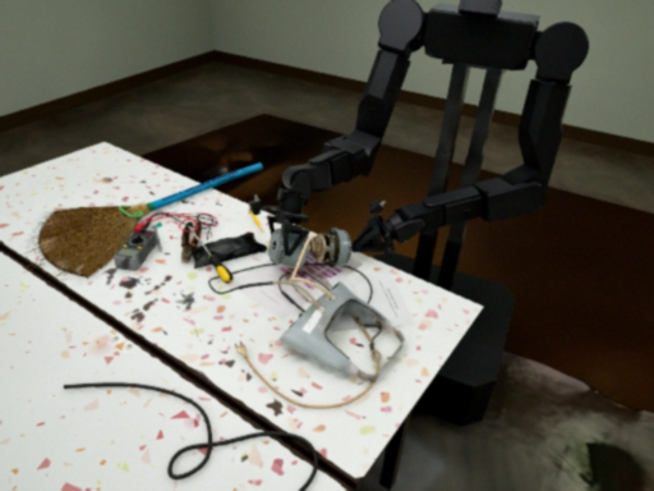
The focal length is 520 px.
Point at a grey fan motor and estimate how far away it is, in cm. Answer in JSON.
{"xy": [334, 248], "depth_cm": 130.8}
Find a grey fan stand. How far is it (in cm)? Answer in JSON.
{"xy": [313, 330], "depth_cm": 107.4}
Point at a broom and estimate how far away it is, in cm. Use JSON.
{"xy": [92, 247], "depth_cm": 136.6}
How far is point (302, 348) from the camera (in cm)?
106.9
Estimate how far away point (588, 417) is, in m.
1.911
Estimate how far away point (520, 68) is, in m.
1.298
